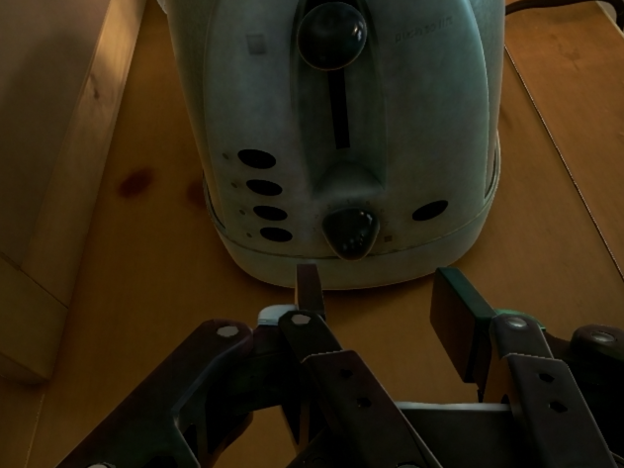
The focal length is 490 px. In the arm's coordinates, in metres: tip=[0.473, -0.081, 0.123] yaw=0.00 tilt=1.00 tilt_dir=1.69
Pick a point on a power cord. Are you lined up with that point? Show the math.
Power cord: pixel (622, 6)
Going straight down, the gripper lands at: (378, 382)
Gap right in the image: about 0.213 m
Gap up in the image: about 0.288 m
Image right, in the arm's axes = (cos(yaw), sin(yaw)) = (cos(0.00), sin(0.00)) = (1.000, 0.000)
Image up, in the arm's axes = (-sin(yaw), cos(yaw)) = (0.000, 1.000)
Move = gap right * image right + gap up * image up = 0.213 * (1.000, 0.000) + 0.288 * (0.000, 1.000) = (0.213, 0.288) m
New position = tip + move = (0.473, -0.081) + (0.213, 0.288) = (0.686, 0.207) m
Length of the move = sqrt(0.213^2 + 0.288^2) = 0.358 m
Lined up (within 0.02 m)? 0.358 >= 0.02, so no
